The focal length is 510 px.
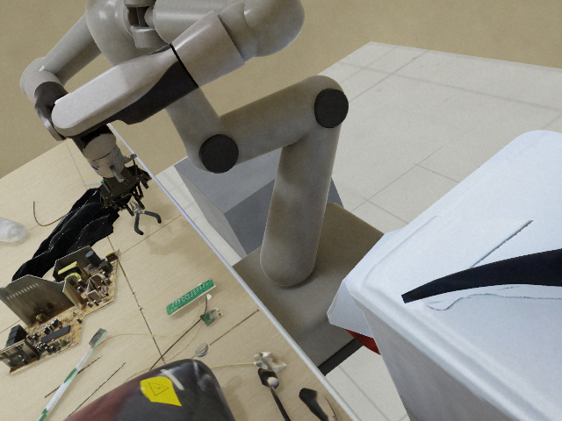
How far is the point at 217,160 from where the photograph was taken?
1332mm

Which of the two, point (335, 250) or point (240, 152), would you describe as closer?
point (240, 152)

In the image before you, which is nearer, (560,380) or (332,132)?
(560,380)

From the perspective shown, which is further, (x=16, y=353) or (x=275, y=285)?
(x=275, y=285)

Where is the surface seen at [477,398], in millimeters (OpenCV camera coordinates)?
(265, 254, 684)

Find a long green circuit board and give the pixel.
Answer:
(183,301)

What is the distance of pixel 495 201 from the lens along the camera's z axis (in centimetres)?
89.6

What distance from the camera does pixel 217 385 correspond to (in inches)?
25.73

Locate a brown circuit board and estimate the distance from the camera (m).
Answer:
(49, 310), 1.029 m

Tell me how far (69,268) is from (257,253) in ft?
2.780

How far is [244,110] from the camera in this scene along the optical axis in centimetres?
137.6

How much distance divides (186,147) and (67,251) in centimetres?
39.5

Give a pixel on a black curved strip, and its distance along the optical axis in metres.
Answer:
(549, 264), 0.735 metres

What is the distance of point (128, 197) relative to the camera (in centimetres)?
132.4

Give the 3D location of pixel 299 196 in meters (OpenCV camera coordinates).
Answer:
(0.056, -0.043, 1.495)

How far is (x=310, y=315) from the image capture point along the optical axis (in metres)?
1.502

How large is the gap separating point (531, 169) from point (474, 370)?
430 mm

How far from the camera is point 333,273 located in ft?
5.256

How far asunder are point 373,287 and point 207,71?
0.442 metres

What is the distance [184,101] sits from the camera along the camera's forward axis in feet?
4.128
